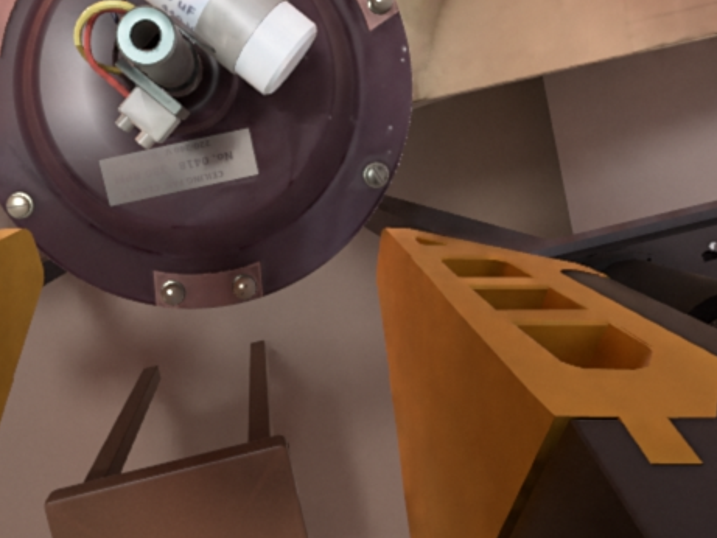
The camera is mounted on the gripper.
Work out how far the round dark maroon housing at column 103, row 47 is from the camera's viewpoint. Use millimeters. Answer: 138 mm
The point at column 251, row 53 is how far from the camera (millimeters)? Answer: 114 mm
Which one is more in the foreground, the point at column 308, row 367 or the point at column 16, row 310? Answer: the point at column 16, row 310
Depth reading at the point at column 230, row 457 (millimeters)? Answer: 657 mm
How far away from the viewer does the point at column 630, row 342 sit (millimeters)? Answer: 57 mm
